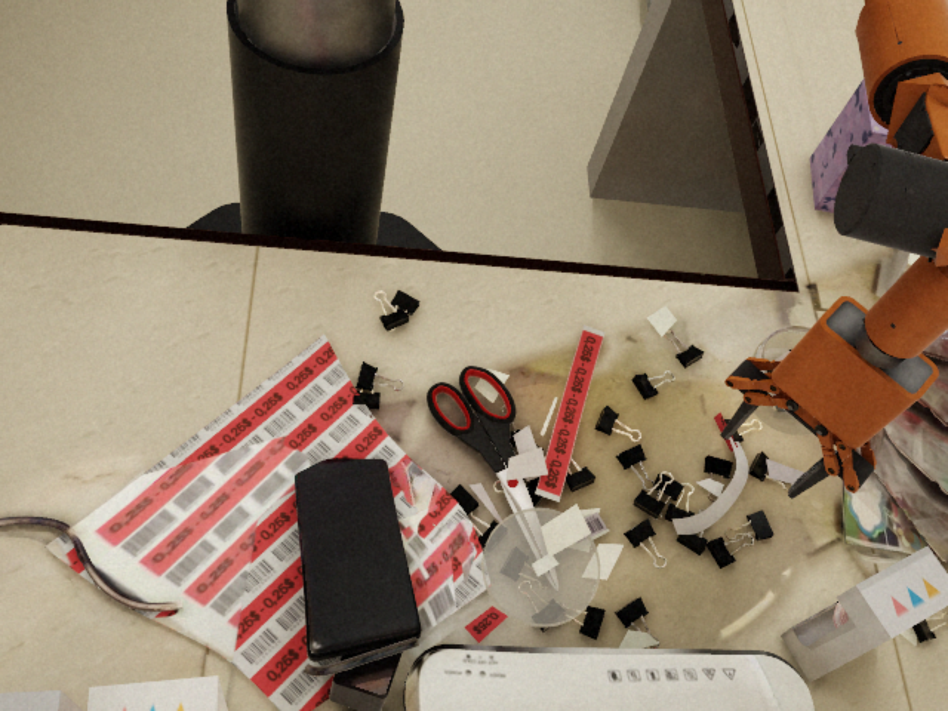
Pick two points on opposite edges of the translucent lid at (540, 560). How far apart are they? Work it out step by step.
True size ≈ 10.2 cm
Opposite edges: (540, 508), (540, 626)
Size in pixels = 626 − 508 = 118 px
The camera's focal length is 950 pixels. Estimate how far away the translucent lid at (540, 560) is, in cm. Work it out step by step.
Depth = focal length × true size ÷ size in pixels = 950 × 10.2 ÷ 118 = 82.1 cm
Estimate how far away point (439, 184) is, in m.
2.061
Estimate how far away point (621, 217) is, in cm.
210.0
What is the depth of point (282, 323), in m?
0.917
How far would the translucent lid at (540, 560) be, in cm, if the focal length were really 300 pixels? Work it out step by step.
Depth = focal length × true size ÷ size in pixels = 300 × 10.2 ÷ 118 = 25.9 cm
